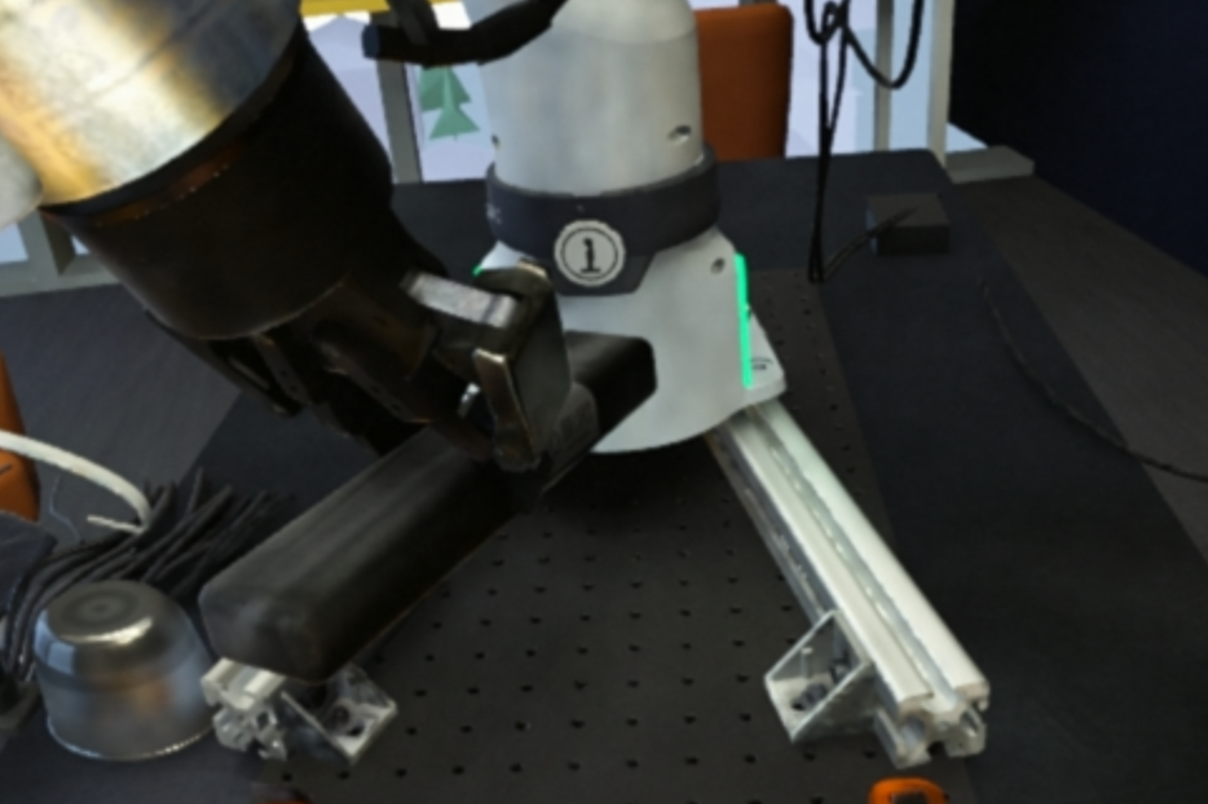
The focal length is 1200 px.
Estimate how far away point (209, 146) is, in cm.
26.2
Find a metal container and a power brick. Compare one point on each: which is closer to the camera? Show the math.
Metal container: pixel (129, 631), depth: about 55.4 cm
Power brick: pixel (277, 589), depth: about 33.1 cm
Compare the depths: 33.1 < 55.4
Closer to the camera: power brick
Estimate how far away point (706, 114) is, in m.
2.04
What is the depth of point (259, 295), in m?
0.29
